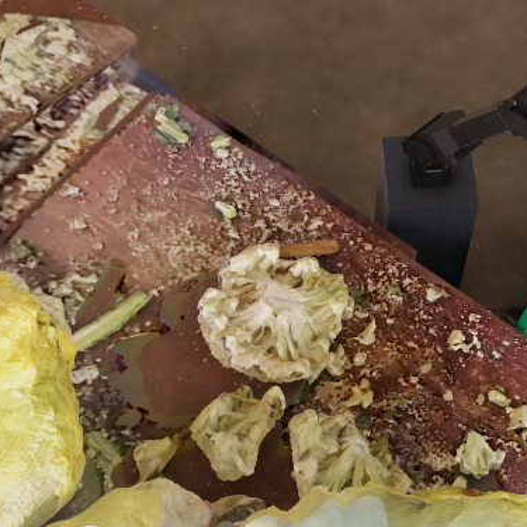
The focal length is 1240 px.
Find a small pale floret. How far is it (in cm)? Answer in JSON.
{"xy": [474, 453], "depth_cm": 173.0}
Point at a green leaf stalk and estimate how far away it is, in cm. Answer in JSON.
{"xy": [122, 311], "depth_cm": 190.9}
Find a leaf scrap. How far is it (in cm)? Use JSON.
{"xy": [177, 132], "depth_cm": 206.1}
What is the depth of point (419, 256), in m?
2.101
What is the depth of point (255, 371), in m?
1.770
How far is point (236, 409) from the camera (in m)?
1.789
